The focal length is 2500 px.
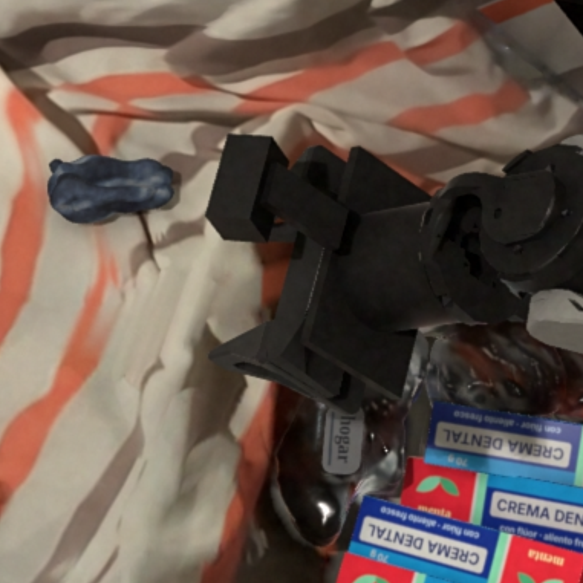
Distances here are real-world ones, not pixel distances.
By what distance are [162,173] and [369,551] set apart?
250 mm

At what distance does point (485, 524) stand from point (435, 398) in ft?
0.271

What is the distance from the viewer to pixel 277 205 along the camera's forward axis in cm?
111.5

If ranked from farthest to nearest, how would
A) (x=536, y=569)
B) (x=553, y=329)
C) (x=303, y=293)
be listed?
1. (x=536, y=569)
2. (x=303, y=293)
3. (x=553, y=329)

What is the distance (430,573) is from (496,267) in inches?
15.73

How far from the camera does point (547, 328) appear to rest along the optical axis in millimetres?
1072

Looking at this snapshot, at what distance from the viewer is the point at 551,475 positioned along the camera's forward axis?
1445 mm

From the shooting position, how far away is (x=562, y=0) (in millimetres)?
2228

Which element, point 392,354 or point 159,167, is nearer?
point 392,354

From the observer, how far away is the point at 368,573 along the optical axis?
57.04 inches

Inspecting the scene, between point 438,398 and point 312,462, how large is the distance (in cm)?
9.0

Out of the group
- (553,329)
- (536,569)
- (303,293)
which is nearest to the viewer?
(553,329)

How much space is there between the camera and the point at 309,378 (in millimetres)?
1167

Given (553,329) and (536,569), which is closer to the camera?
(553,329)

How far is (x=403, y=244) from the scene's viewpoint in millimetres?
1131

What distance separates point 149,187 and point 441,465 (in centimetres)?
23.5

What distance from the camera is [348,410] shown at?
3.920ft

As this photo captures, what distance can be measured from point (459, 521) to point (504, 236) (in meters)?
0.394

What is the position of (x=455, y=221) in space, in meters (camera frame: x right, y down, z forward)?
(0.073, -0.032, 1.121)

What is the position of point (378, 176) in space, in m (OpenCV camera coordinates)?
(0.041, -0.054, 1.185)

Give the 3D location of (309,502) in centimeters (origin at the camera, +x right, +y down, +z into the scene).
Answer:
(1.1, 12.1, 144.0)

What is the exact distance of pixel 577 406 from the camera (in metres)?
1.466

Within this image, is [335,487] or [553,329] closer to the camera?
[553,329]
